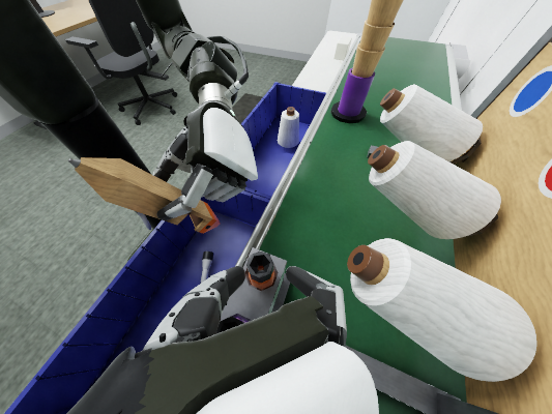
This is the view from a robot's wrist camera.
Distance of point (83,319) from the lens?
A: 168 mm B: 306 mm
B: 306 mm
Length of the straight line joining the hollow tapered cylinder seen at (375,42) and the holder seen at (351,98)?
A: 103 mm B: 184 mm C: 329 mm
A: 103 mm
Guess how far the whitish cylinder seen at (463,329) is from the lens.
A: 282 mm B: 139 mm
B: 139 mm
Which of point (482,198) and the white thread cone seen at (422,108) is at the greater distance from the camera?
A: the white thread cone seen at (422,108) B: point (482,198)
A: the white thread cone seen at (422,108)
